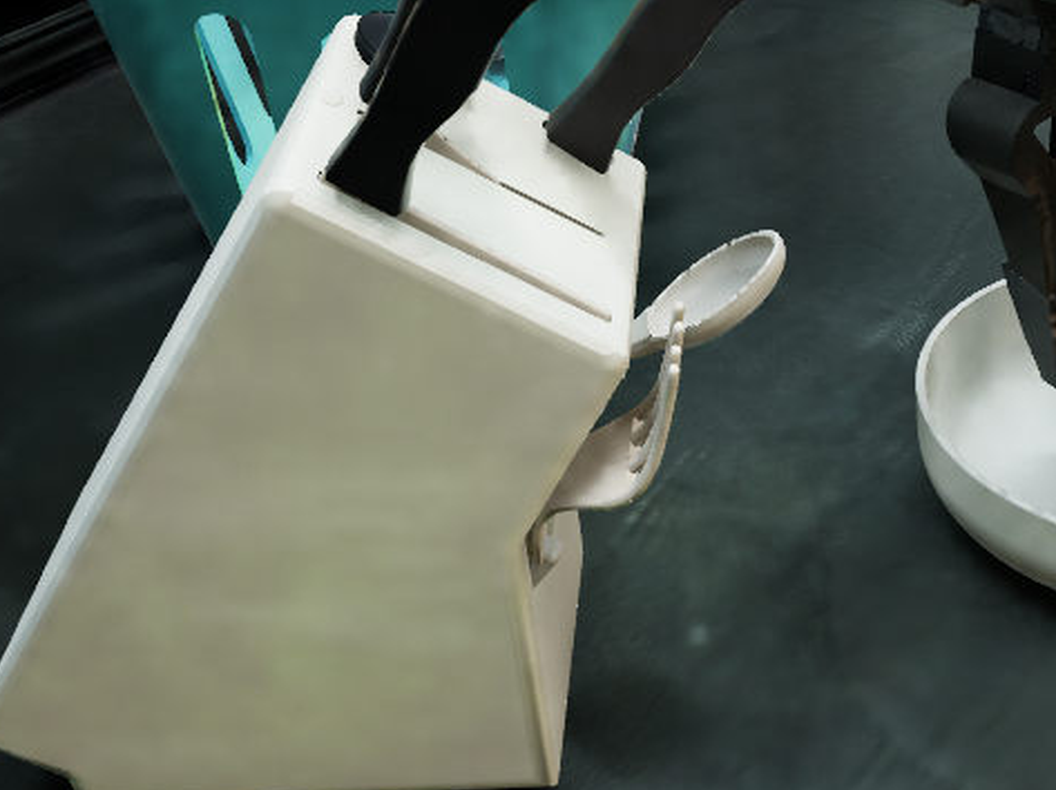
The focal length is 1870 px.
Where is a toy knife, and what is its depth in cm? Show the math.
Position in the image: (657, 43)
Edge pixels: (631, 11), (691, 66)
Size in pixels = sqrt((691 - 631)^2 + (66 - 11)^2) = 81 px
Physical size: about 1.4 cm
Depth = focal length * physical size / size in pixels = 1870 * 1.4 / 81 = 32.3 cm
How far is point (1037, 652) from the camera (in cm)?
39.5
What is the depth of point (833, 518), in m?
0.434
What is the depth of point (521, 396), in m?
0.308
